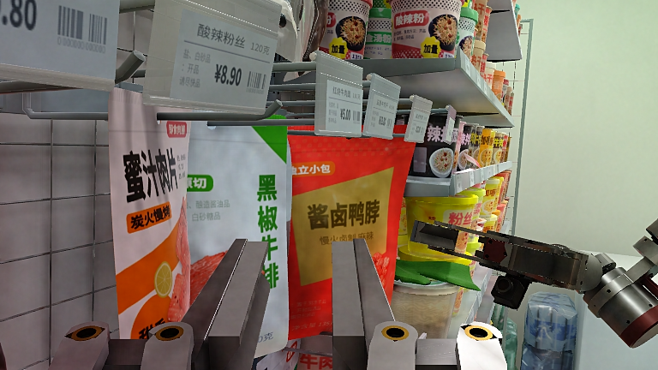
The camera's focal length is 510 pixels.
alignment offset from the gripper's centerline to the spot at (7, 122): left by 10.4 inches, then up by 0.5 inches
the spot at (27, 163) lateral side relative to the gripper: left
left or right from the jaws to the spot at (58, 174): left
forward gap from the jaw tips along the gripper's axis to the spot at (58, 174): 11.9 inches
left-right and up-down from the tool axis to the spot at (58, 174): left by 9.7 inches, then down by 1.7 inches
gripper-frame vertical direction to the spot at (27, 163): down
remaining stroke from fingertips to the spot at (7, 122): 10.4 inches
